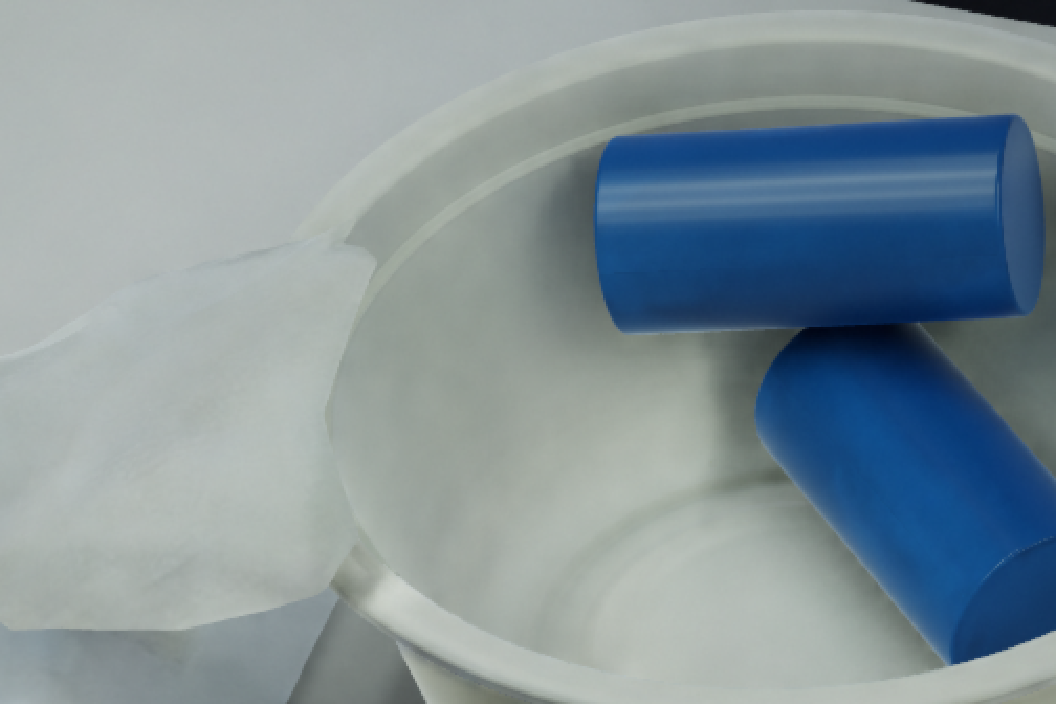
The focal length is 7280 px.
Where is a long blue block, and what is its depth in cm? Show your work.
Location: (956, 185)
Edges: (595, 238), (1043, 214)
Apparent size = √((1043 − 595)² + (238 − 214)²) = 449 px
True size ≈ 6.5 cm
Distance = focal length × true size ÷ apparent size = 7280 × 6.5 ÷ 449 = 105.4 cm
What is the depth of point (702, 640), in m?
1.062
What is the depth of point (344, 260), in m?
1.004
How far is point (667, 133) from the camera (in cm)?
107.7
